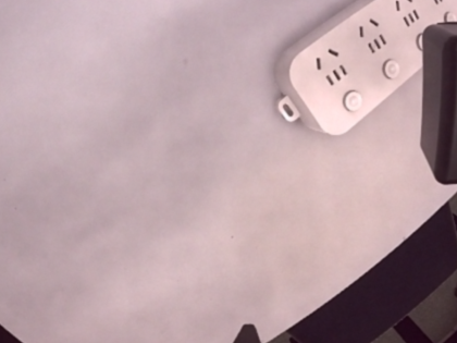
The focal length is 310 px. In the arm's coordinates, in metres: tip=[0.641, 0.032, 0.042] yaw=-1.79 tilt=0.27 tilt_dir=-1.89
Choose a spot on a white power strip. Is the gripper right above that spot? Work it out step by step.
White power strip: at (340, 90)
Where the gripper would land: (211, 209)
Gap right in the picture: about 0.089 m
Gap up in the picture: about 0.094 m
Picture right, in the arm's axes = (cos(yaw), sin(yaw)) = (cos(-1.79), sin(-1.79)) = (-0.217, -0.976)
Picture up, in the arm's axes = (-sin(yaw), cos(yaw)) = (0.976, -0.217)
Move = gap right * picture right + gap up * picture up = 0.089 * (-0.217, -0.976) + 0.094 * (0.976, -0.217) = (0.072, -0.107) m
Target = tip + move = (0.641, 0.032) + (0.072, -0.107) = (0.713, -0.075) m
Length of the move = sqrt(0.072^2 + (-0.107)^2) = 0.129 m
Lined up (within 0.02 m)? 0.129 >= 0.02, so no
